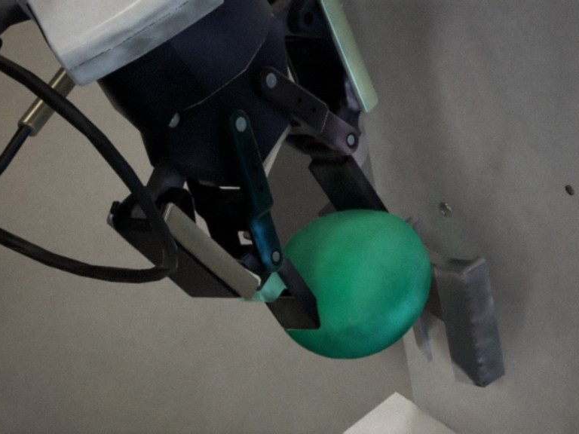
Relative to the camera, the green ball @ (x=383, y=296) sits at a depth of 1.21 m.
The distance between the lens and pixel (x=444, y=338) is 1.40 m.
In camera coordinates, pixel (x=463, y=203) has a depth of 1.32 m.
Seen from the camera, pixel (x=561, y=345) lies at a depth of 1.32 m.
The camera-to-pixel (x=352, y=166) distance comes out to 1.23 m.
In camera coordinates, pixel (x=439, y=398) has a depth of 1.44 m.
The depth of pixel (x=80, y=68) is 1.07 m.
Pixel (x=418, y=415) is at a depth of 1.46 m.
